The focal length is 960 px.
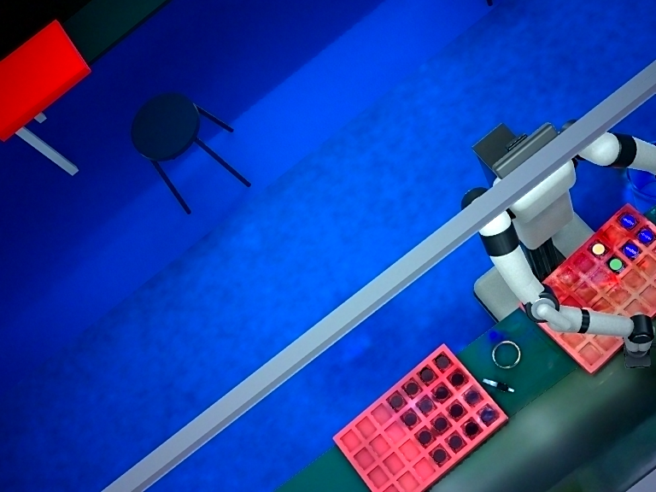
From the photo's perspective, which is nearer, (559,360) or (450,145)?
(559,360)

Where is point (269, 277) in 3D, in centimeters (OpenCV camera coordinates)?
(-24.7, 13.1, 405.9)

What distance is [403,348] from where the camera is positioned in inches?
148.38

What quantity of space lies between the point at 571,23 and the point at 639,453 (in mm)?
2027

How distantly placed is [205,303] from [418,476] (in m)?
1.58

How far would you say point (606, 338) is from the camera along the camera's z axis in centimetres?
279.4

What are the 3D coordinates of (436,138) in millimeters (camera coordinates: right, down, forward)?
(456, -449, 4036)

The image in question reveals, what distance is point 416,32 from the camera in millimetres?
4248

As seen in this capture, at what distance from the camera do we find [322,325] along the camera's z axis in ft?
6.30

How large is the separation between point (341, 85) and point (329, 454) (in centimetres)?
189.3

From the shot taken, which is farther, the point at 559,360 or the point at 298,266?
the point at 298,266

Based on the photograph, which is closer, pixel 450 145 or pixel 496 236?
pixel 496 236

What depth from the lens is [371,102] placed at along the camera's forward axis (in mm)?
4197

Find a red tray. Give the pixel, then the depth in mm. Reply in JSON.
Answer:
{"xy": [383, 458], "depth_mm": 2865}

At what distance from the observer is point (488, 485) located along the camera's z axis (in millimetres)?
2777

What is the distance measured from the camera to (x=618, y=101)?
6.191ft

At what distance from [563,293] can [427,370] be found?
467mm

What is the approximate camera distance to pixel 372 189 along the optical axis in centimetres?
404.9
